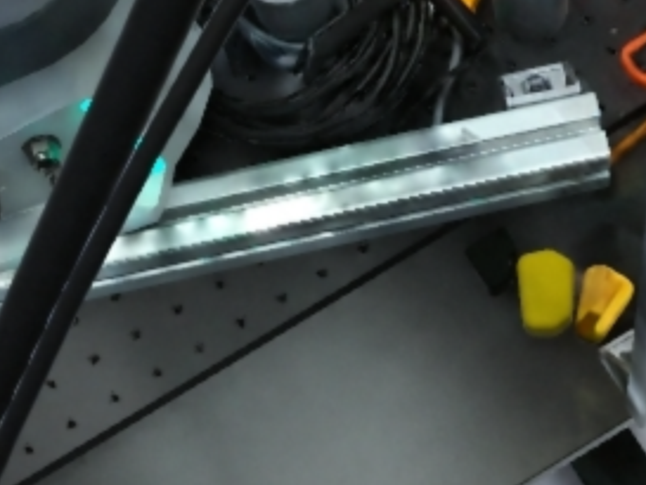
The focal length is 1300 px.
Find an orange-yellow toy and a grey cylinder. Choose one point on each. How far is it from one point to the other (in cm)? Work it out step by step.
Orange-yellow toy: pixel (599, 285), depth ≈ 67.6 cm
Grey cylinder: pixel (528, 10), depth ≈ 70.4 cm
Offset across the image ≈ 15.3 cm
Depth offset = 70.4 - 67.6 = 2.8 cm
Straight-line distance = √(offset across the image² + depth offset²) = √(15.3² + 2.8²) = 15.6 cm
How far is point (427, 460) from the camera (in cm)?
66.5
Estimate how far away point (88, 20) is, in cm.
56.9
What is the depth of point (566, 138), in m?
0.68
